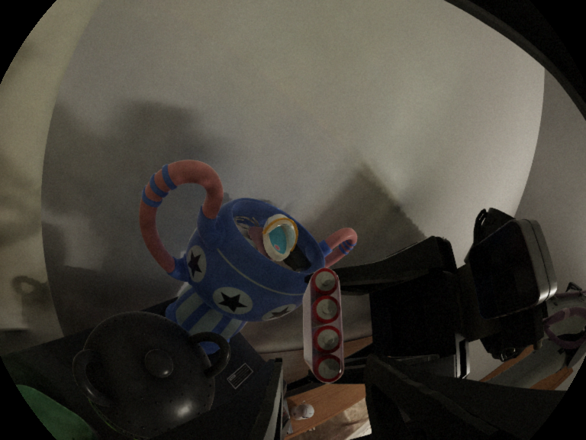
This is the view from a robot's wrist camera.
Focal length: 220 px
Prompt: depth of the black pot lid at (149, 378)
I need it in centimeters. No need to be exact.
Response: 11cm

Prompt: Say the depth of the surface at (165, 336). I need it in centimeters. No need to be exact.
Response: 15cm

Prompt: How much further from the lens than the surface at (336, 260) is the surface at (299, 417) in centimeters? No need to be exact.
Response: 33cm

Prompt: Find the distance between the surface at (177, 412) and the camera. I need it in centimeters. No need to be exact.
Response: 10cm

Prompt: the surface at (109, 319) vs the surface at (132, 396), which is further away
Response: the surface at (109, 319)

